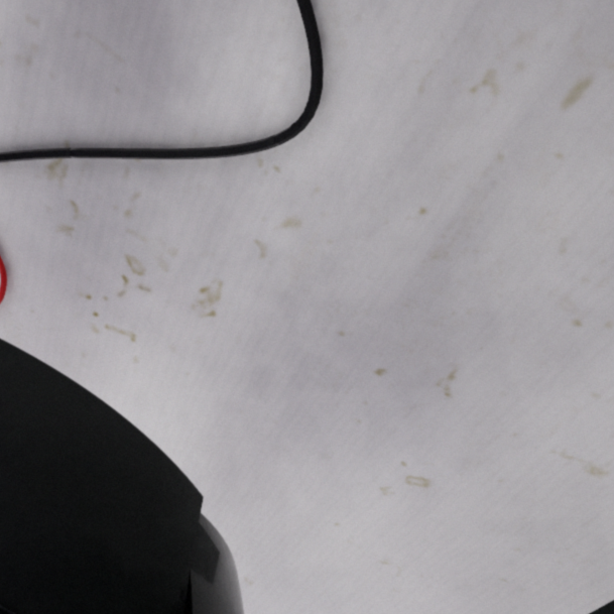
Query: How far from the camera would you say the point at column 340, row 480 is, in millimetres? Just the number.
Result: 337
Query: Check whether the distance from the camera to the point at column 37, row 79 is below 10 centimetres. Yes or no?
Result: no
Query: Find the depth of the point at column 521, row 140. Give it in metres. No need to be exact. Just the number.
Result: 0.23
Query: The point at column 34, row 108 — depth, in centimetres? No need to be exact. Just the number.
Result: 26
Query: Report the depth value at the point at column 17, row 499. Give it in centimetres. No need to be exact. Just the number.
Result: 6
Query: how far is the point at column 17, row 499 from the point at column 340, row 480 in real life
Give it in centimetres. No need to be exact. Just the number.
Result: 29
